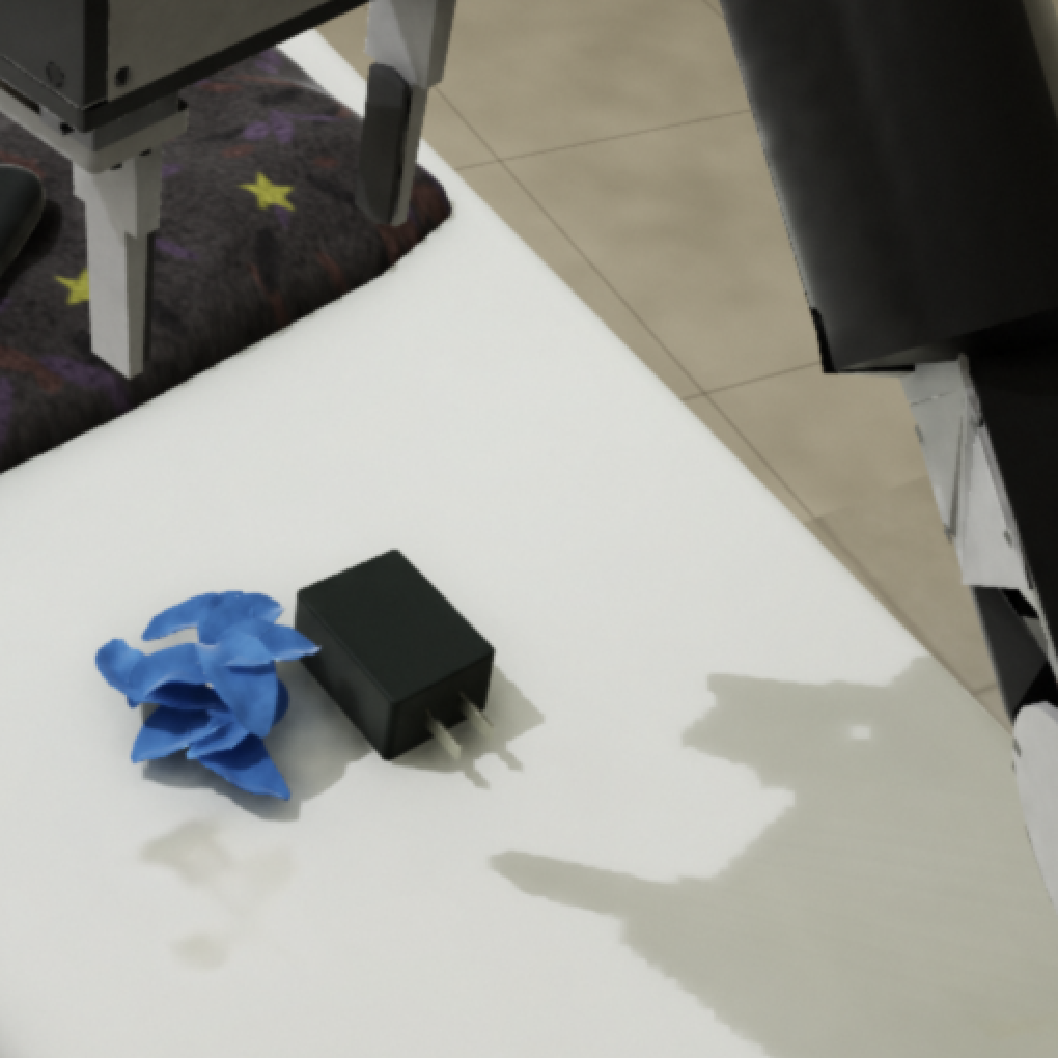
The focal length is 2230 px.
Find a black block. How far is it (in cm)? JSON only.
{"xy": [370, 621], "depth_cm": 66.2}
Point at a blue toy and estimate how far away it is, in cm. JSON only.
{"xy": [231, 652], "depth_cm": 63.7}
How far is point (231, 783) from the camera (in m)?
0.640
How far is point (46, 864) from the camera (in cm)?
60.9
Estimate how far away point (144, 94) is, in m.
0.456
